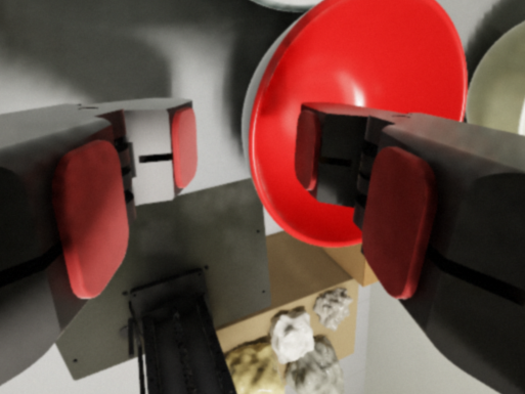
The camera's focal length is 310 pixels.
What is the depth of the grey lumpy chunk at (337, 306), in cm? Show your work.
Physical span ≈ 11.9 cm
Endpoints: (319, 318), (351, 298)
Span in pixels = √((351 − 319)² + (318 − 298)²) = 38 px
Depth = focal length × physical span ÷ span in pixels = 310 × 11.9 ÷ 38 = 97.1 cm
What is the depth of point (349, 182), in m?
0.13
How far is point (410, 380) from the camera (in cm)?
157.2
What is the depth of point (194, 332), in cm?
66.8
